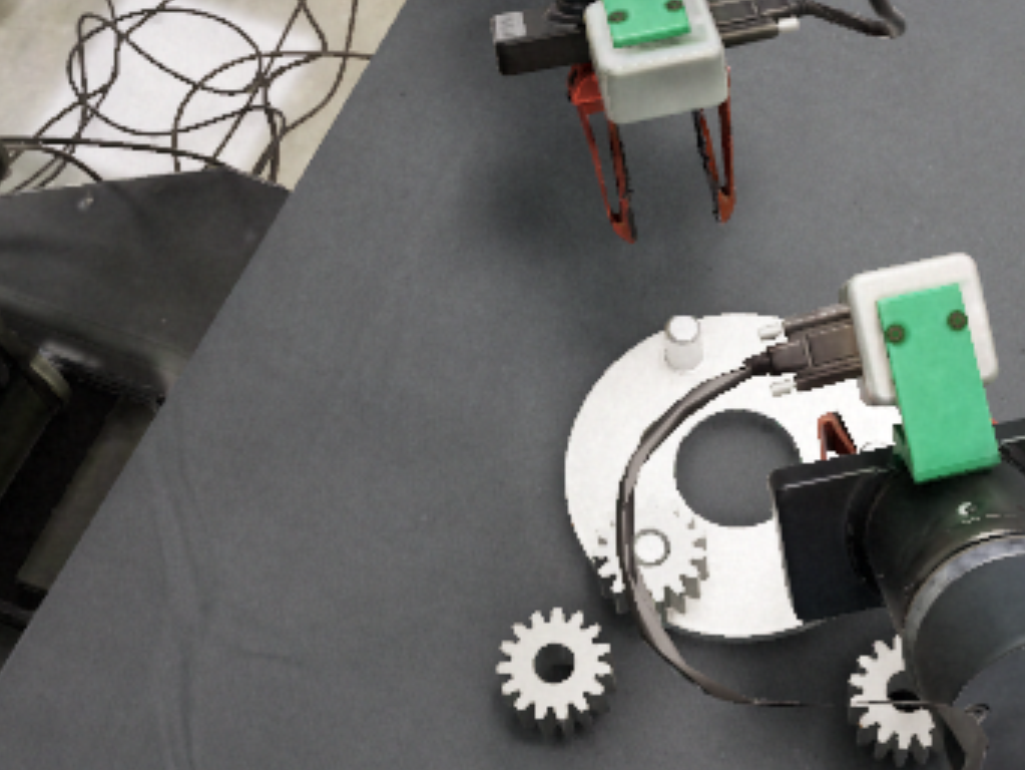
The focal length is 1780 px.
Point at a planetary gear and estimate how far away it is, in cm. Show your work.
Location: (689, 551)
Endpoints: (664, 505), (684, 616)
Span in pixels = √((684 - 664)² + (616 - 505)²) = 113 px
Actual span ≈ 4.2 cm
Distance = focal length · actual span / span in pixels = 1780 · 4.2 / 113 = 66.2 cm
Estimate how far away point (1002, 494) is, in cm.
53.3
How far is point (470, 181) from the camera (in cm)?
78.3
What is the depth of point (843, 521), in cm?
57.1
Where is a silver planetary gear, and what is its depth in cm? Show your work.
Location: (557, 705)
Endpoints: (536, 611), (574, 723)
Span in pixels = √((574 - 536)² + (723 - 611)²) = 118 px
Actual span ≈ 4.4 cm
Distance = focal length · actual span / span in pixels = 1780 · 4.4 / 118 = 66.4 cm
